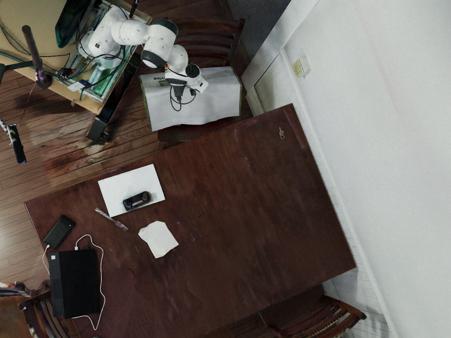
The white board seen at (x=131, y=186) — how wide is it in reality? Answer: 0.20 m.
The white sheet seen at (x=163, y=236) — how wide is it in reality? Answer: 0.13 m.
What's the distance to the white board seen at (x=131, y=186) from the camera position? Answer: 3.24 m.
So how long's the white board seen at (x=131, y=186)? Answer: 0.30 m.
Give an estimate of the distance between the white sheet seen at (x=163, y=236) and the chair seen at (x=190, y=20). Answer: 1.14 m.
